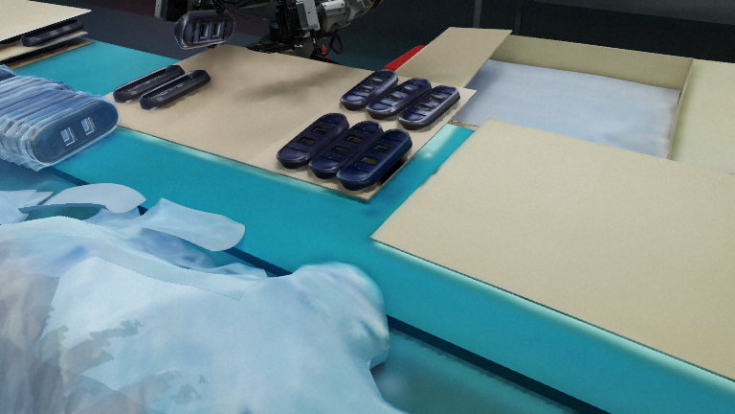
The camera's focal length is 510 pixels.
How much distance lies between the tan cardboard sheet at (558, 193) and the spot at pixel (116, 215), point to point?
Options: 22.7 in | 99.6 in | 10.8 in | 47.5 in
22.7 in

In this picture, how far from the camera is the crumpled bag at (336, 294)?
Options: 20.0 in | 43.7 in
20.0 in

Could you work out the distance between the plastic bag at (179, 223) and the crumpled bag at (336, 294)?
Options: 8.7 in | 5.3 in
8.7 in

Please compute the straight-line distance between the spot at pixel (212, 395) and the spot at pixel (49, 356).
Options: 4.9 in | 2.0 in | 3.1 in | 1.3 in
4.9 in

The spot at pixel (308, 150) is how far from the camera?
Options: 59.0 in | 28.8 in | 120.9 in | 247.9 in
28.8 in

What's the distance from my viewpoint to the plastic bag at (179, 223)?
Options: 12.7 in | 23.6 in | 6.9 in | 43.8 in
23.6 in

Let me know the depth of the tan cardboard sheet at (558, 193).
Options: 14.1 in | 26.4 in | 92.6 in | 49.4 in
26.4 in

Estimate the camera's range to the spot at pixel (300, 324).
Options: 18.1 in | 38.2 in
18.1 in

